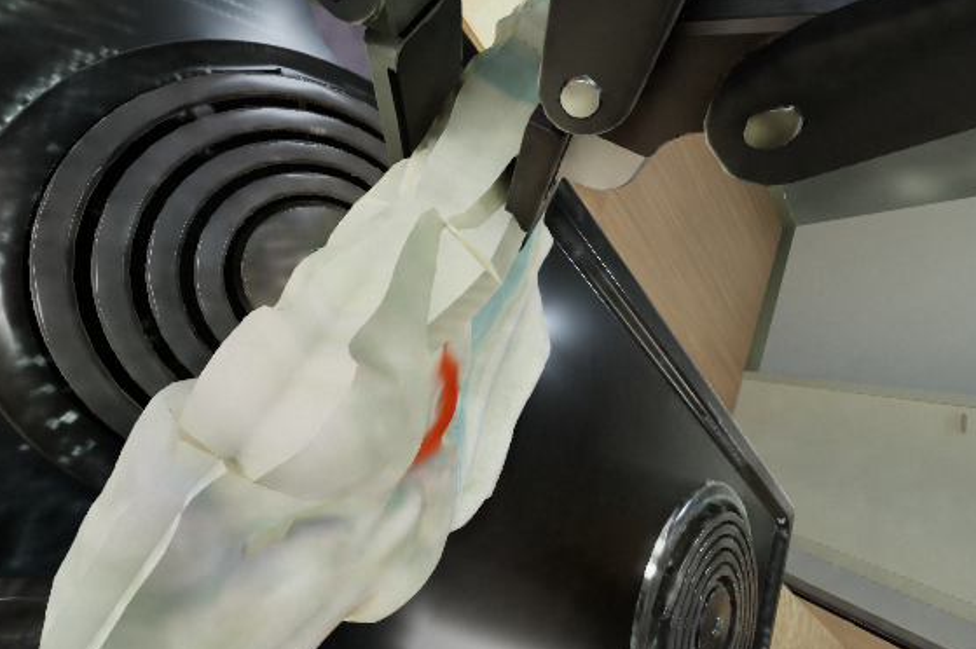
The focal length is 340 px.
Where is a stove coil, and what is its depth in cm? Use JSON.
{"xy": [287, 224], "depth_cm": 12.6}
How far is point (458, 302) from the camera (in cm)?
6.4
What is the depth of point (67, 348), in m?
0.095
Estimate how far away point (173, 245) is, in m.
0.108
